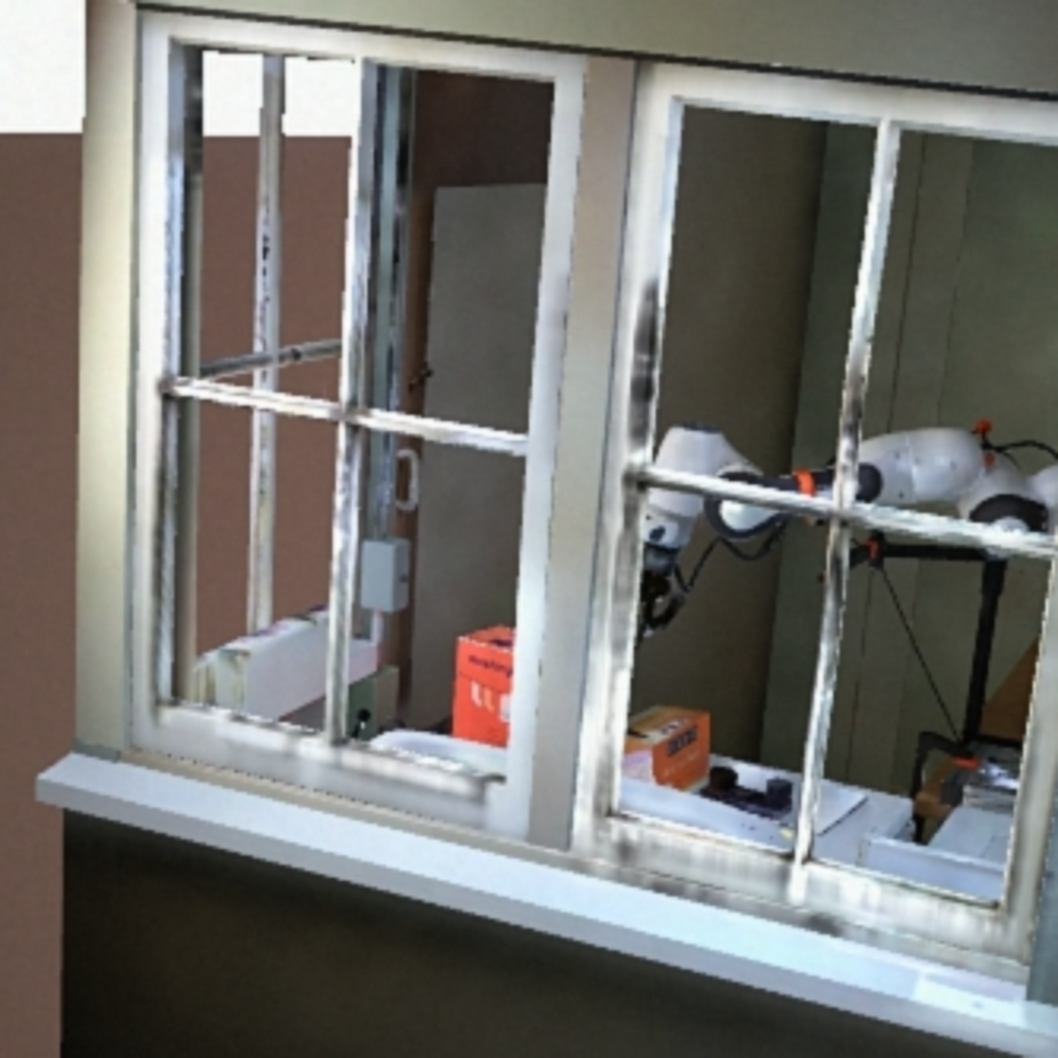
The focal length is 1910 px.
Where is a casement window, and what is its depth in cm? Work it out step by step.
Pixel: (407, 603)
Edge pixels: (308, 788), (365, 32)
Size in the image = √((365 - 308)² + (788 - 32)²) = 758 px
Real size ≈ 92.6 cm
Distance from the camera = focal length × real size / size in the image = 1910 × 92.6 / 758 = 233.3 cm
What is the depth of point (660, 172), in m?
2.107
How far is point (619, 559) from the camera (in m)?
2.227
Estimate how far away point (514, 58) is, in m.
2.132
